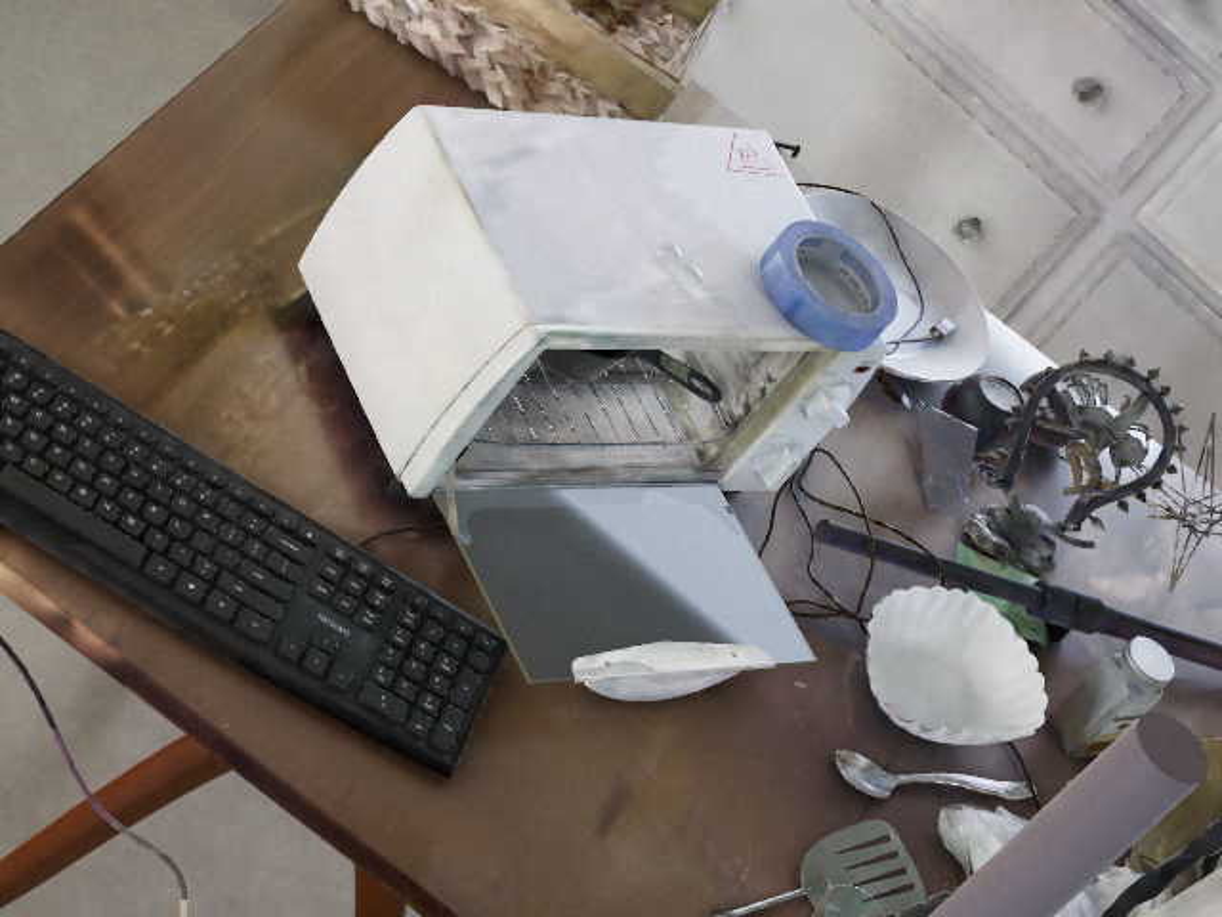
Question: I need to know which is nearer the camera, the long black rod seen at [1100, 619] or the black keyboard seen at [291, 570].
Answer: The black keyboard

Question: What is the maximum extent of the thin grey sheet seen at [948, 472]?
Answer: 0.3 feet

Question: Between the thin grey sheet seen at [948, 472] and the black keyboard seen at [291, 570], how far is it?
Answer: 2.3 feet

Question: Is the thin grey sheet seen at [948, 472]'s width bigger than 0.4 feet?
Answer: No

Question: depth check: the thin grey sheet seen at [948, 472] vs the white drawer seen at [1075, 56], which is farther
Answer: The white drawer

